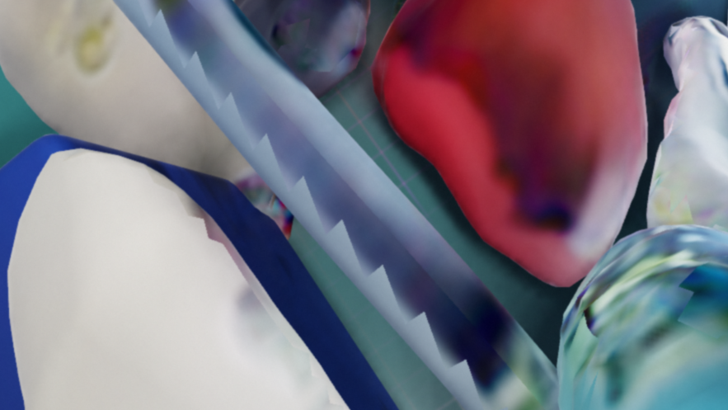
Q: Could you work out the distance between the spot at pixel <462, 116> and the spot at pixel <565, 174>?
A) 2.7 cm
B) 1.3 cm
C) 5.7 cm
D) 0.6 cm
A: C) 5.7 cm
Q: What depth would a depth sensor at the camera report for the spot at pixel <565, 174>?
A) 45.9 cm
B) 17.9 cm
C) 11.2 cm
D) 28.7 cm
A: D) 28.7 cm
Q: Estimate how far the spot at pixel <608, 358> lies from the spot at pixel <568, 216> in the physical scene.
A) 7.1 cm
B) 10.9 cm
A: B) 10.9 cm
